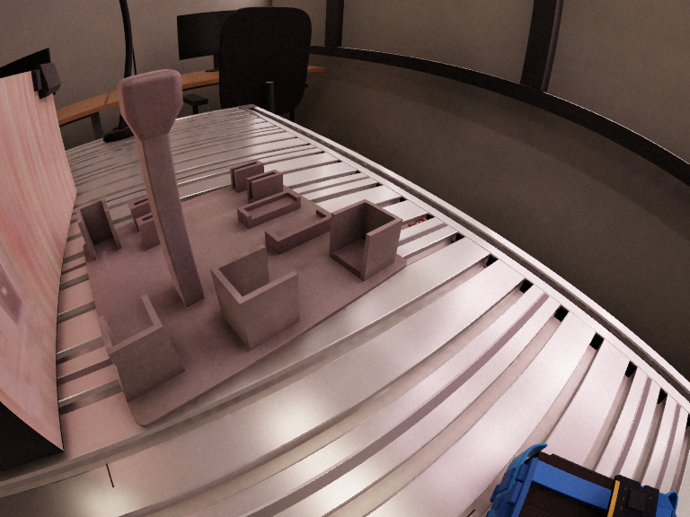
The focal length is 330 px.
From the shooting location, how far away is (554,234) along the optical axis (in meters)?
1.29

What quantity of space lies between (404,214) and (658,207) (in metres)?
1.27

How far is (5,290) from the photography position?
0.11m

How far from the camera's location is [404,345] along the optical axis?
0.629 feet

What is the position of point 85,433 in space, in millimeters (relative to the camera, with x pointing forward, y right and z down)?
(118, -141, 95)

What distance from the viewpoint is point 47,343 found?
0.462ft

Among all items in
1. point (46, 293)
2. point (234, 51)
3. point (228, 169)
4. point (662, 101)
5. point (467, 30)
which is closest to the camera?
point (46, 293)

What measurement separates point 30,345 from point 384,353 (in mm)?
213

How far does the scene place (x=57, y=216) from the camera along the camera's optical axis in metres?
0.23

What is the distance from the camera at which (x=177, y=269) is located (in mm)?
177

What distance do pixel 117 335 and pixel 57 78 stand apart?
1.033ft

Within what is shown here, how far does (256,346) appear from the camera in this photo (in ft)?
0.58

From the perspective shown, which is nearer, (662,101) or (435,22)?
(662,101)

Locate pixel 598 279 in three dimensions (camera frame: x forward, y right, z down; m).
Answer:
(1.152, 1.144, 0.095)

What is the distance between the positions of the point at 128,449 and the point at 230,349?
0.09 m

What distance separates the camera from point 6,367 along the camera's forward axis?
8.6cm

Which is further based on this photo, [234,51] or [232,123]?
[234,51]
